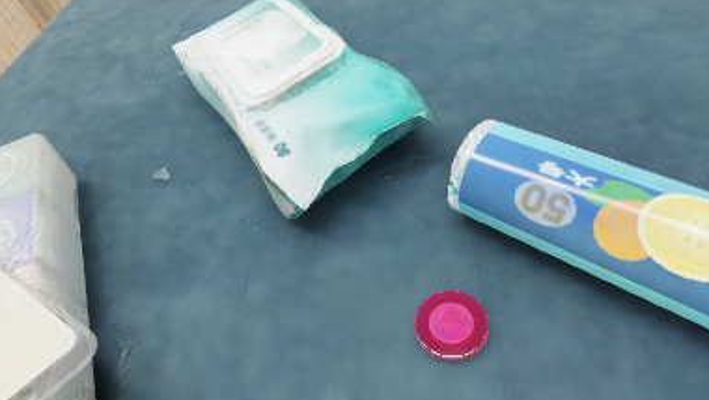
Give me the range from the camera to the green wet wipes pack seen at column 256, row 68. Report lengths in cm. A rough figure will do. 26 centimeters
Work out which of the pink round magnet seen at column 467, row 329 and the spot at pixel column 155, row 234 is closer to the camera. the pink round magnet seen at column 467, row 329
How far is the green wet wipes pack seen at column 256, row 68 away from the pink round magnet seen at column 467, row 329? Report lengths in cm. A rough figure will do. 17 centimeters
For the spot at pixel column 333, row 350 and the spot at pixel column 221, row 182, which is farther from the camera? the spot at pixel column 221, row 182
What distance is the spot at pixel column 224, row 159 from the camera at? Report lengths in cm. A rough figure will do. 30 centimeters
